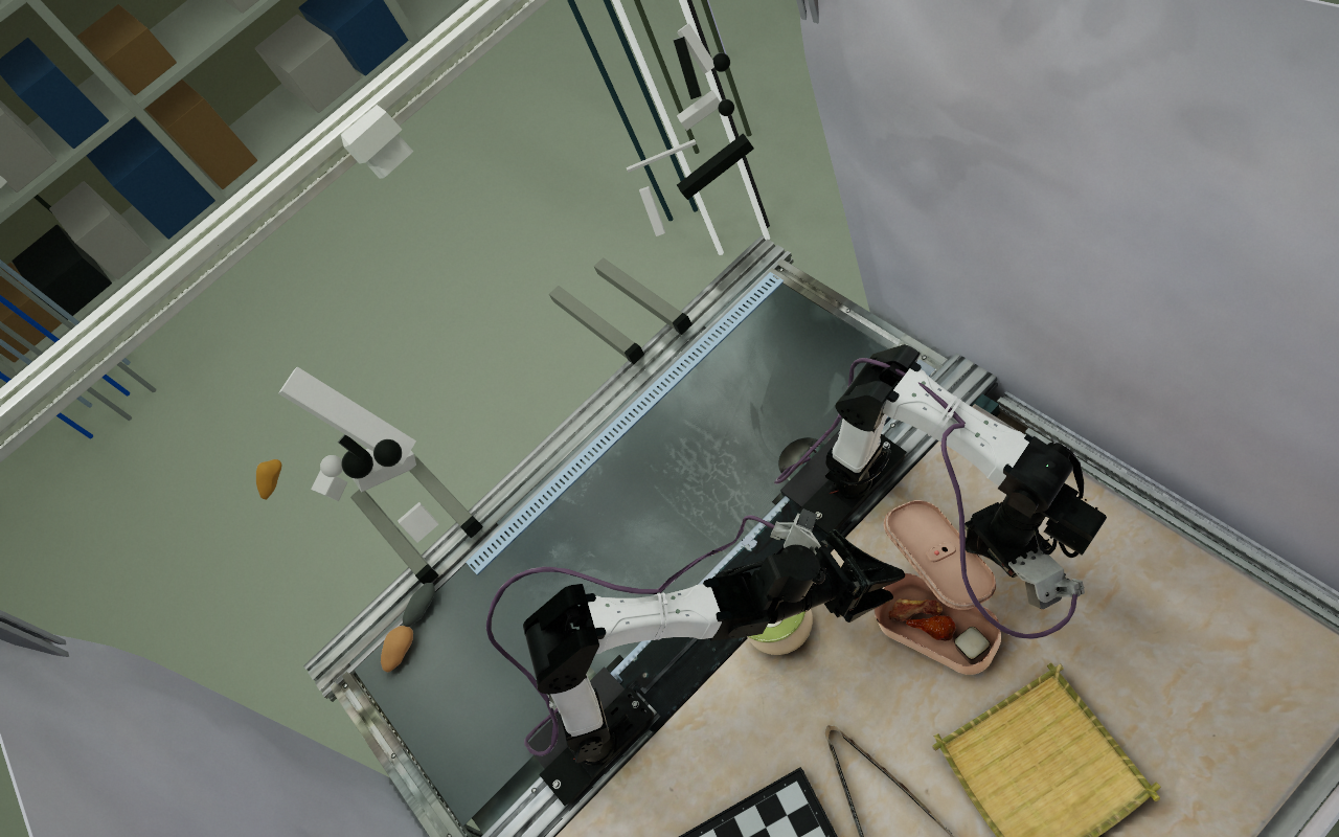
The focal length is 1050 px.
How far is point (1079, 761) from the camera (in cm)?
146.9
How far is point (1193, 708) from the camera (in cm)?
146.6
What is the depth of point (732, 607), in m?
1.409
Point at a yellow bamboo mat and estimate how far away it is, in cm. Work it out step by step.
Location: (1048, 736)
Opposite edges: (980, 815), (1103, 726)
Span in pixels = √((1103 − 980)² + (815 − 726)²) = 152 px
Physical span ≈ 21.5 cm
Depth = focal length × physical span / span in pixels = 1050 × 21.5 / 152 = 148.5 cm
